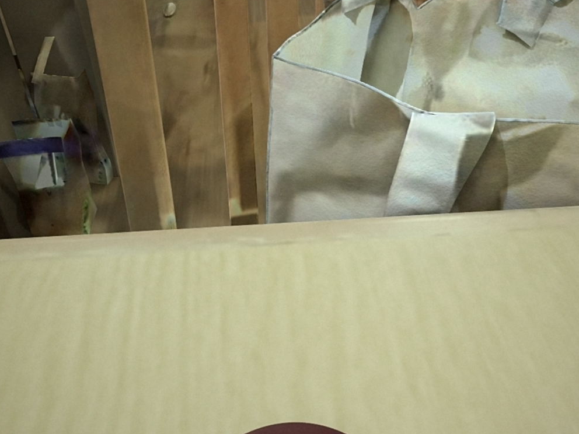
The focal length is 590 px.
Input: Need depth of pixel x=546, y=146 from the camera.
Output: 12.4in
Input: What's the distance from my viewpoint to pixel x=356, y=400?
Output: 8.7in
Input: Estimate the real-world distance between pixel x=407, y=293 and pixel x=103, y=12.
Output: 14.5in
